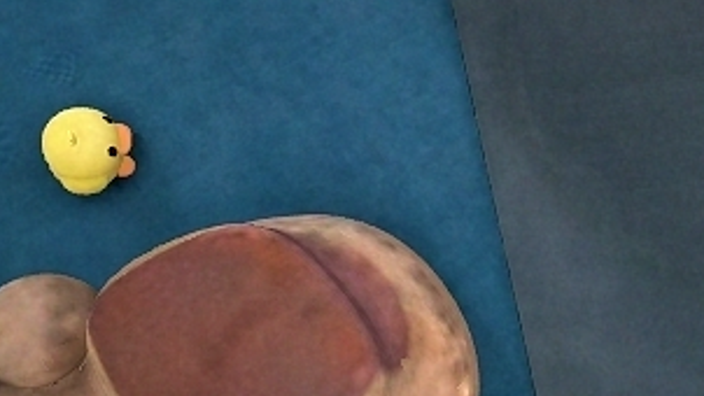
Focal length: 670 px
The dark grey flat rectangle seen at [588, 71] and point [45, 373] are 25.9 centimeters apart.
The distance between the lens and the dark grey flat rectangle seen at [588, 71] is 31.8 centimeters.
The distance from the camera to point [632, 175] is 30.4 centimeters.
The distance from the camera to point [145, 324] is 16.8 centimeters.
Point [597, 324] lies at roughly 28.5 centimeters from the camera.
